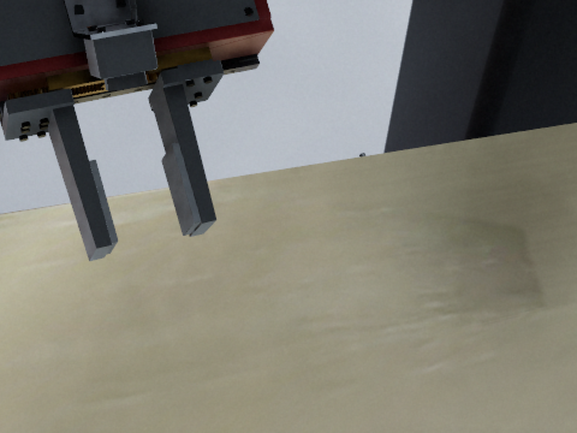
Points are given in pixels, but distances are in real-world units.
Q1. How far from point <102, 52> is point <79, 78>?
A1. approx. 1.3 in

Q2. closest to cam between point <102, 52> and point <385, 57>?
A2. point <102, 52>

Q3. Which lies at the greater depth: point <79, 78> or point <402, 128>?
A3. point <402, 128>

Q4. Tell me how far into the scene point <41, 34> sits, measured from the camera.
A4. approx. 18.4 in

Q5. depth check: point <561, 16> beyond point <9, 63>?
A5. yes

Q6. Let me check the distance from point <385, 57> to point <41, 34>.
A6. approx. 51.0 in

